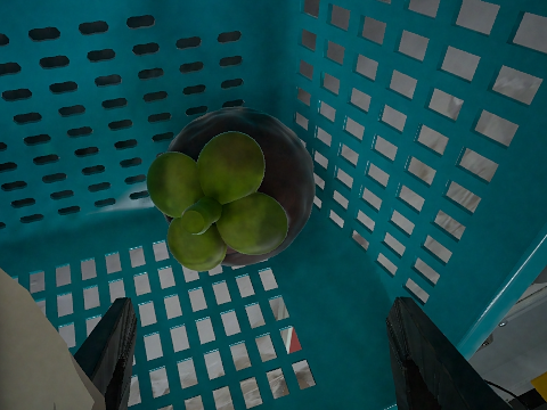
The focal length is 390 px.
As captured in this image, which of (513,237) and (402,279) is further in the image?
(402,279)

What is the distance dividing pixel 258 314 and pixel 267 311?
0.402 ft

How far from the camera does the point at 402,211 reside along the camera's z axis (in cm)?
12.8

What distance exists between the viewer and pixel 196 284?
16.7cm

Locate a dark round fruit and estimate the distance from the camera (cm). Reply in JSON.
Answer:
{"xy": [233, 173], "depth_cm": 11.5}

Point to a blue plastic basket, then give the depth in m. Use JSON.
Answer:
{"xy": [320, 260], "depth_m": 0.173}

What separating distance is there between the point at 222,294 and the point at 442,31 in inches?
7.74

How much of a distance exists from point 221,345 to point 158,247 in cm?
7.1

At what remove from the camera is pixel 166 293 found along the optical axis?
0.16 m

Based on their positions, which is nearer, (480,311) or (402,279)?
(480,311)

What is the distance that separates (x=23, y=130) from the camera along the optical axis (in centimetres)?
13.6

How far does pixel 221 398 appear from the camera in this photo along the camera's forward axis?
35.2cm

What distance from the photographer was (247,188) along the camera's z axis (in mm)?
116

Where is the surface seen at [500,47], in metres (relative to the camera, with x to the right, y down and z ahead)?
(0.047, -0.033, 0.086)

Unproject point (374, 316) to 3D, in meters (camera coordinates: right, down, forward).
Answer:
(0.039, 0.043, 0.157)

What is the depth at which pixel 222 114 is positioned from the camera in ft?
0.44

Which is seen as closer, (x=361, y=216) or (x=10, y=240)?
(x=10, y=240)

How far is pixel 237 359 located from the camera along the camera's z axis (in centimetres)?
31.4

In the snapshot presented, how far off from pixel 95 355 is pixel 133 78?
0.10 metres
